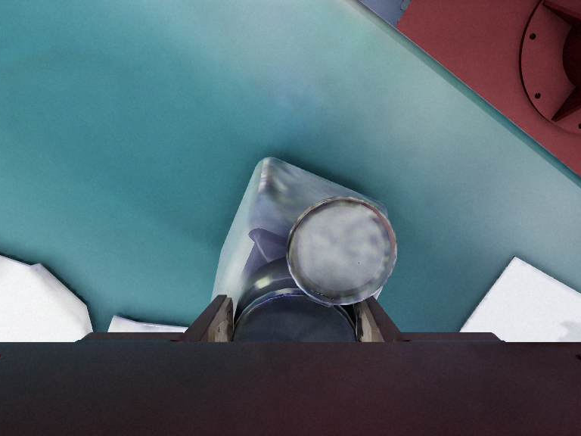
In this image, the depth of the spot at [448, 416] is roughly 3.2 inches.
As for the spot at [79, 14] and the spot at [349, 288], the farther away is the spot at [79, 14].
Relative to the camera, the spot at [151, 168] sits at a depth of 10.9 inches.
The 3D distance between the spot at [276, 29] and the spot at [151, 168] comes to 3.7 inches.
